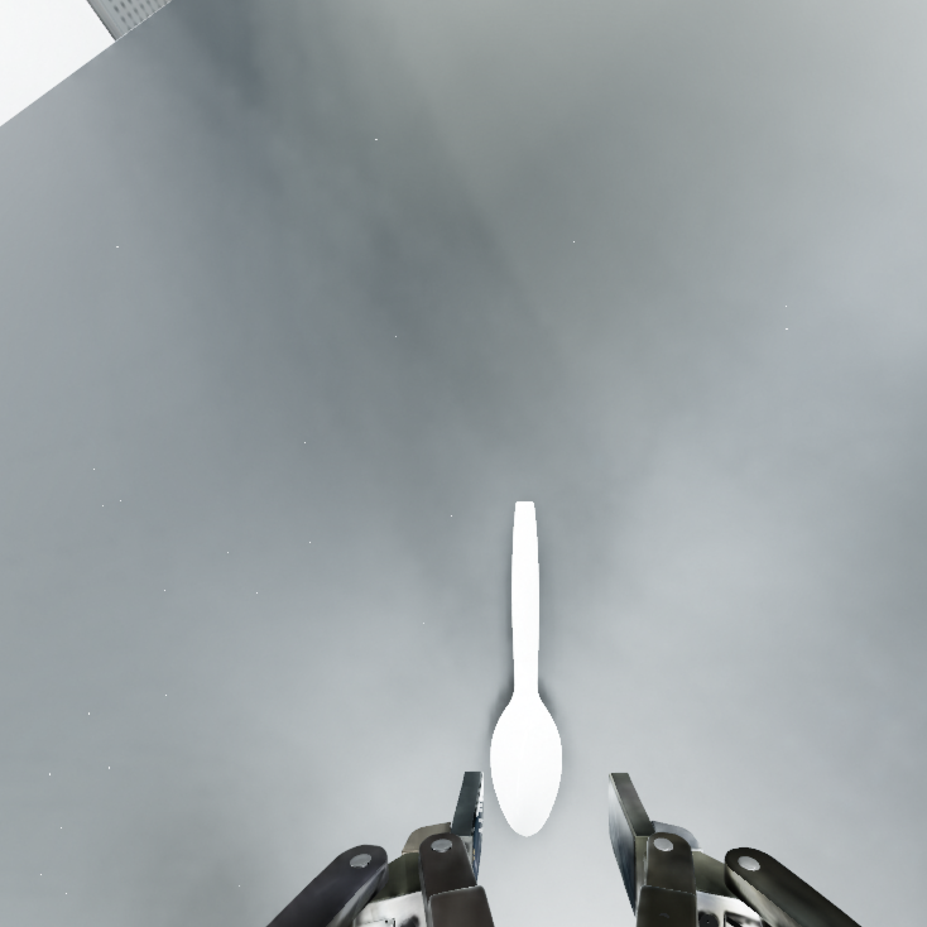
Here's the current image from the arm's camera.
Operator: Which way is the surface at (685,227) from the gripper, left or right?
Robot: right
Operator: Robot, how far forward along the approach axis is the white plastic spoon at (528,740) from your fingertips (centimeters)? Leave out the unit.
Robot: 4.7
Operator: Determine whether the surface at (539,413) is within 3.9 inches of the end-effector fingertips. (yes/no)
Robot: no
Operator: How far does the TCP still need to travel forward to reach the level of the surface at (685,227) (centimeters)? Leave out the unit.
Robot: 9.1
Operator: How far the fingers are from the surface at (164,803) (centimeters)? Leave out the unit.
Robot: 17.5
